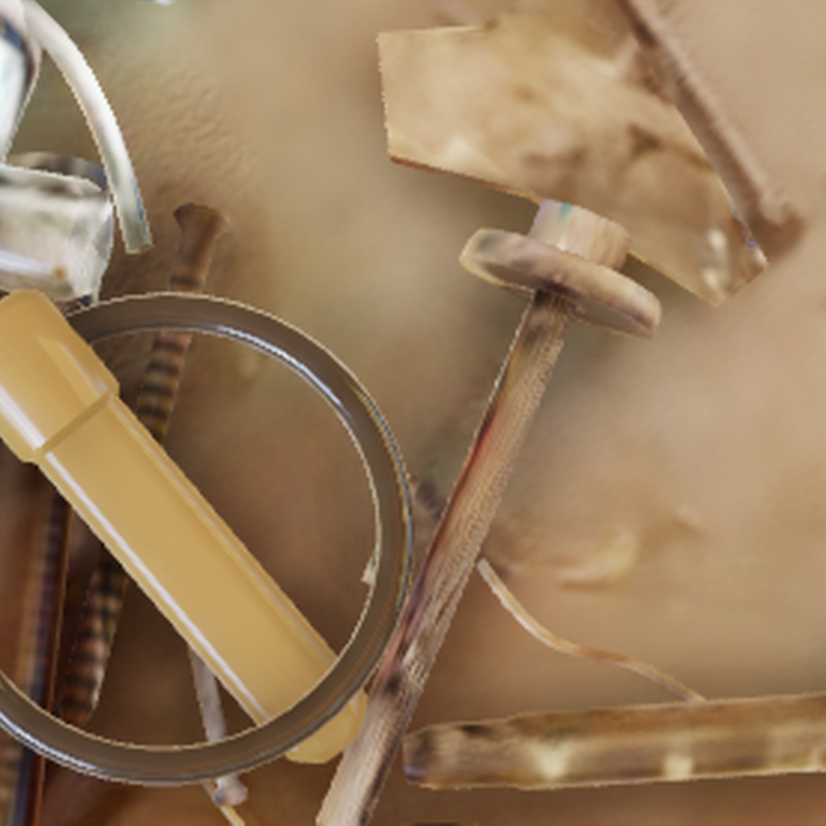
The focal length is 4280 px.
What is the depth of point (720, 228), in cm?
45.6
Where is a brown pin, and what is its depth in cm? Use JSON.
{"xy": [657, 743], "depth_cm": 43.2}
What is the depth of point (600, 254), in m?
0.441
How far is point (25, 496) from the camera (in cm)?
43.2
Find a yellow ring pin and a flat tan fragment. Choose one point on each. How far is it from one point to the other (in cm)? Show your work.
Yellow ring pin: pixel (31, 380), depth ≈ 42.2 cm
Flat tan fragment: pixel (556, 82), depth ≈ 46.0 cm
Difference in the image plane ≈ 5.6 cm
Depth difference = 46.0 - 42.2 = 3.8 cm
Straight-line distance = √(difference in the image plane² + depth difference²) = √(5.6² + 3.8²) = 6.8 cm
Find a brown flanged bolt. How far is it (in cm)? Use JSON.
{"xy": [547, 266], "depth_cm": 43.4}
